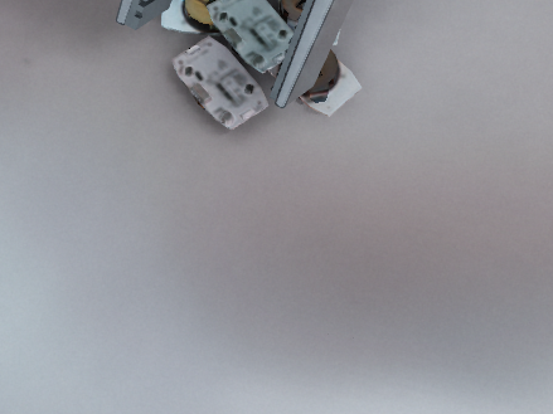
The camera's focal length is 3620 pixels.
Give me the depth of point (213, 301).
(A) 1077 millimetres
(B) 2984 millimetres
(C) 1792 millimetres
(D) 4968 millimetres
Answer: (A)
What is the direct line distance between point (213, 301) and point (137, 312)? [mm]
Answer: 23 millimetres
How far is point (137, 312) from where the picture was taken?
(A) 1074 millimetres
(B) 2102 millimetres
Answer: (A)
If I drew a straight line from point (411, 157) to point (466, 162), how long would it be? [mm]
Answer: 17 millimetres
Find the depth of point (466, 162).
(A) 1103 millimetres
(B) 354 millimetres
(C) 624 millimetres
(D) 200 millimetres
Answer: (A)
camera to point (321, 355) distance pls
(A) 1069 millimetres
(B) 1809 millimetres
Answer: (A)
Can you tell how far point (284, 139) is from the camera?
(A) 2191 millimetres
(B) 1555 millimetres
(C) 3086 millimetres
(D) 1104 millimetres
Answer: (D)
